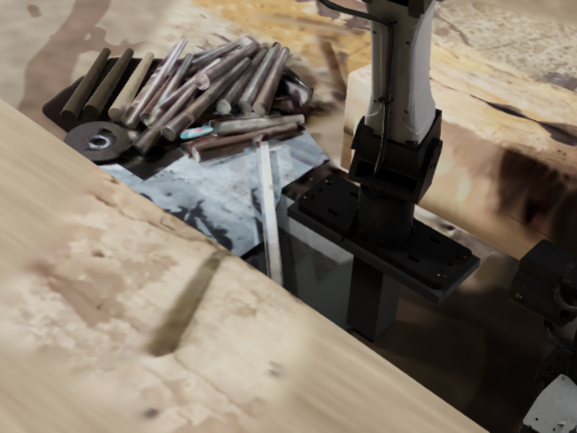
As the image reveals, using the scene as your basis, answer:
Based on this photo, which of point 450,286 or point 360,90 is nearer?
point 450,286

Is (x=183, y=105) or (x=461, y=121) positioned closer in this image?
(x=461, y=121)

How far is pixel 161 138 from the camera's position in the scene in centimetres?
166.9

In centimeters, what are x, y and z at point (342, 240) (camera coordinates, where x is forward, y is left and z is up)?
(133.2, -5.9, -2.6)

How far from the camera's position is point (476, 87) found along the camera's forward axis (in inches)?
62.42

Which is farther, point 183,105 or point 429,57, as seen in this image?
point 183,105

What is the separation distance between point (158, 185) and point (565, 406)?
25.31 inches

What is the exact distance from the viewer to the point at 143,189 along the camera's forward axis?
5.222ft

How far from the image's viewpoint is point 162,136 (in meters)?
1.67

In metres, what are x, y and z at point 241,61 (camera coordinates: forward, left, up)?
(1.759, 0.068, 0.225)

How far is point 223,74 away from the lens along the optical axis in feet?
5.69

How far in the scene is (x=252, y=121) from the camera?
5.530 ft

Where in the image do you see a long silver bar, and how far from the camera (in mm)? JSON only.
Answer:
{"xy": [272, 267], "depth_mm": 1477}

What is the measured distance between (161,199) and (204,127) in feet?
0.46

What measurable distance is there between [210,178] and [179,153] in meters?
0.07

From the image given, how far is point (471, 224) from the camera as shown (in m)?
1.57

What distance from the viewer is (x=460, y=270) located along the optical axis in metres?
1.30

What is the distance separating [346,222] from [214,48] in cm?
54.9
